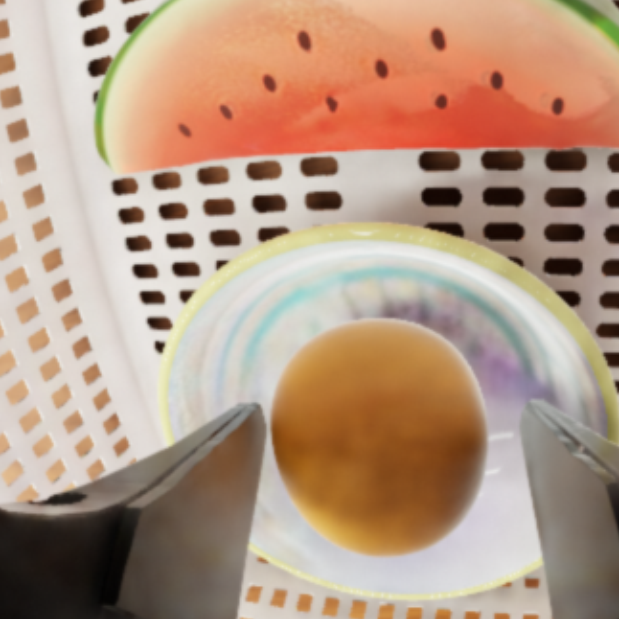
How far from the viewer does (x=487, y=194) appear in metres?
0.15

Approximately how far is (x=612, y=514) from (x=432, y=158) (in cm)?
10.3

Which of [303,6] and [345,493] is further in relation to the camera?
[345,493]

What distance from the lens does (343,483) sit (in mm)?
123

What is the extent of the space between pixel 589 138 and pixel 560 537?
0.290ft

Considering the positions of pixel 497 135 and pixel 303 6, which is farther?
pixel 497 135

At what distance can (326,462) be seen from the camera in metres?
0.12

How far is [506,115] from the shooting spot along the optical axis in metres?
0.12

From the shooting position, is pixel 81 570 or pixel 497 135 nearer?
pixel 81 570

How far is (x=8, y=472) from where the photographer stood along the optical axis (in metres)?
0.29

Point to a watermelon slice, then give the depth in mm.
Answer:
[462,29], 98 mm

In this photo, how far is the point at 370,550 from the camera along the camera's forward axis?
0.440 ft

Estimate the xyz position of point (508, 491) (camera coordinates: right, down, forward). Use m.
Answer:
(0.059, 0.054, 0.161)

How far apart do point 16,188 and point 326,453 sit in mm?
119

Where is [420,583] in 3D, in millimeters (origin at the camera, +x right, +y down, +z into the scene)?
(33, 85, 164)

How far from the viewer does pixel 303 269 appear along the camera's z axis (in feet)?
0.47

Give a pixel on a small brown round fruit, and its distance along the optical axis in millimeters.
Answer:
[376,389], 121 millimeters

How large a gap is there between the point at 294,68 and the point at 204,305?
5.7cm

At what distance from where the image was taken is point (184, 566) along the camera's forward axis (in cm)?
9.4
